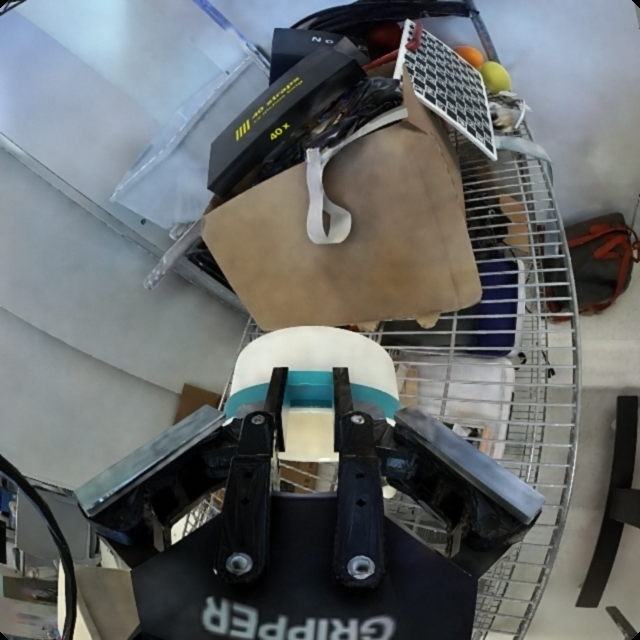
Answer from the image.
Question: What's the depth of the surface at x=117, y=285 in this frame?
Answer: Roughly 89.2 centimetres.

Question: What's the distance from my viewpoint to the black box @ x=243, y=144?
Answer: Close to 35.1 centimetres.

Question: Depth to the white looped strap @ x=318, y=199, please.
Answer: The camera is 28.8 centimetres from the white looped strap @ x=318, y=199.

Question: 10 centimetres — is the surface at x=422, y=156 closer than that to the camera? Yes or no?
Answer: No

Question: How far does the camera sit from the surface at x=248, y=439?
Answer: The camera is 9.4 centimetres from the surface at x=248, y=439.

